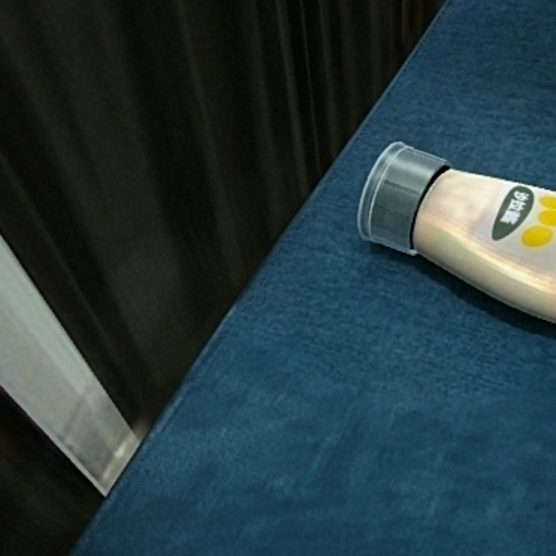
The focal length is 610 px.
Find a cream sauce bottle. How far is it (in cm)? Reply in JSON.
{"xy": [544, 271], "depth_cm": 28.4}
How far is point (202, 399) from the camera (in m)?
0.323
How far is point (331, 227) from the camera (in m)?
0.375
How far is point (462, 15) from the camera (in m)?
0.471
